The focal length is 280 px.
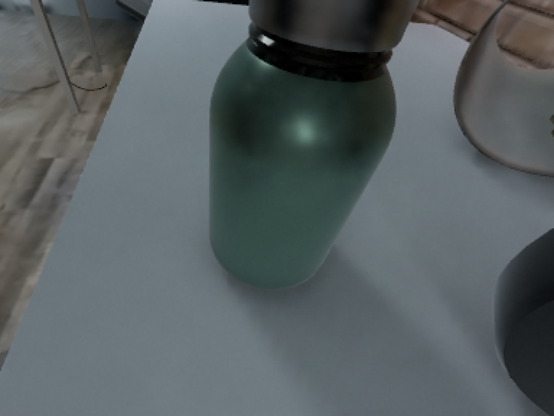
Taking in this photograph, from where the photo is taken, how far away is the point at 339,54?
0.071 metres

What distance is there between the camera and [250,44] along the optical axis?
82 mm

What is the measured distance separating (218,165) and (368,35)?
0.057m

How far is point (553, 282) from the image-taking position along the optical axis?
0.282 ft

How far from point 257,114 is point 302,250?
0.190ft

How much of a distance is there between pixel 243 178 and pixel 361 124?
1.50 inches

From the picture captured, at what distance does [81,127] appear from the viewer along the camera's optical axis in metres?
1.391

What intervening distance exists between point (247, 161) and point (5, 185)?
1.492 m

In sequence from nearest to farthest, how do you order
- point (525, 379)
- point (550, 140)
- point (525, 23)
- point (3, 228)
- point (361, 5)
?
point (361, 5)
point (525, 379)
point (550, 140)
point (525, 23)
point (3, 228)

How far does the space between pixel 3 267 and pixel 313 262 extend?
1.177 meters

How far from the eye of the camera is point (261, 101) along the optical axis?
7.6cm

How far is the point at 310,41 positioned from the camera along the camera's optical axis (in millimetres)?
68

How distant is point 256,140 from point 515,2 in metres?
0.693

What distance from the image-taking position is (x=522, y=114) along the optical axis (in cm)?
30.8

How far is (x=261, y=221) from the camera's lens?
10.0 cm

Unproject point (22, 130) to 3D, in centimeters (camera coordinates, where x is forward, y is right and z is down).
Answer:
(129.0, -131.7, -39.7)

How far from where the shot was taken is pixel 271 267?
0.120 meters

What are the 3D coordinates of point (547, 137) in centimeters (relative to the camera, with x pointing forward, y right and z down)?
(28.7, 24.6, -6.5)

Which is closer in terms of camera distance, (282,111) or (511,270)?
(282,111)

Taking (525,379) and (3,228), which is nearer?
(525,379)

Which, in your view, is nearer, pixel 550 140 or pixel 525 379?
pixel 525 379

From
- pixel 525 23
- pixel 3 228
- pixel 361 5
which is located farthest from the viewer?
pixel 3 228

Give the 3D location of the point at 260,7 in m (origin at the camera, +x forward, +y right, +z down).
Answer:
(0.070, -0.005, -0.050)
